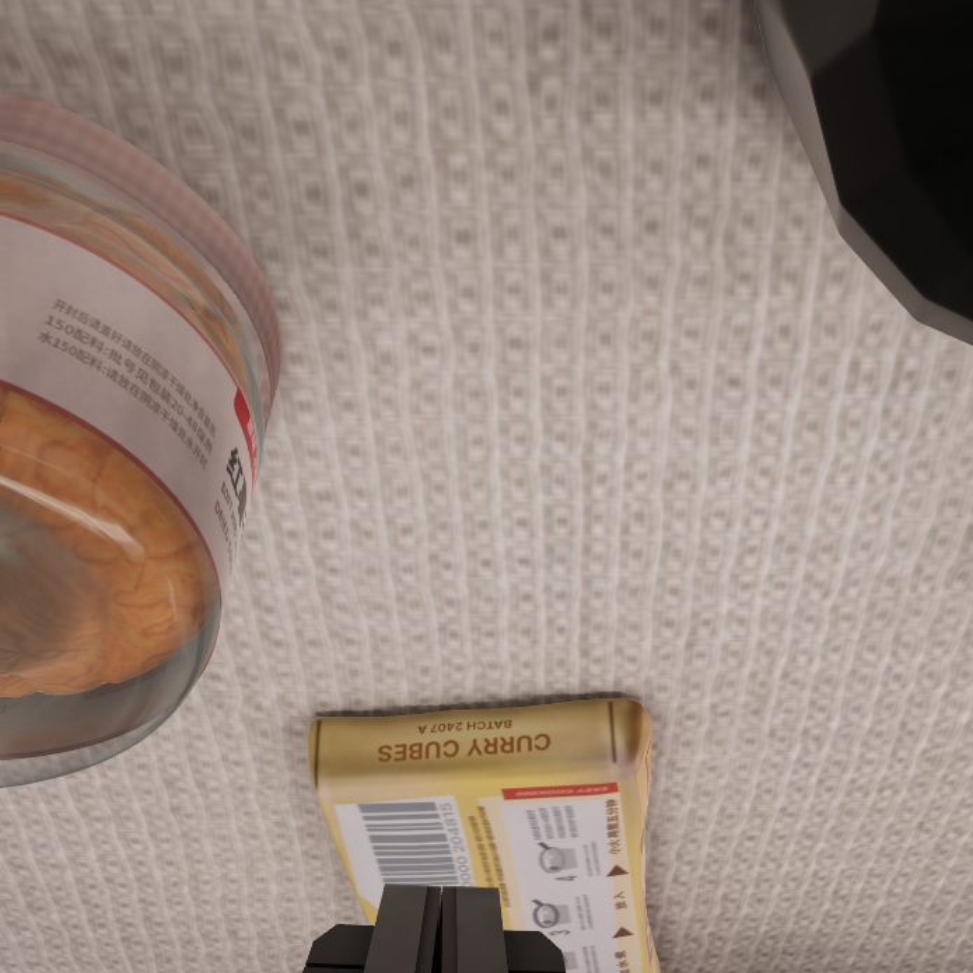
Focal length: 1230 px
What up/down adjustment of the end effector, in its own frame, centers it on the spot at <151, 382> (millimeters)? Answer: 70 up
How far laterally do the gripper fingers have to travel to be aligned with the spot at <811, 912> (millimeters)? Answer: 103 right
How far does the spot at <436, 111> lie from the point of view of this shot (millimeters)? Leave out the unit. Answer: 189
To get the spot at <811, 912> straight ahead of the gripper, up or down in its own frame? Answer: down
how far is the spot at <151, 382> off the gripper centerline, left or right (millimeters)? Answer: 39 left
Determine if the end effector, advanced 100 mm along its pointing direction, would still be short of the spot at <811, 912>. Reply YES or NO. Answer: YES.
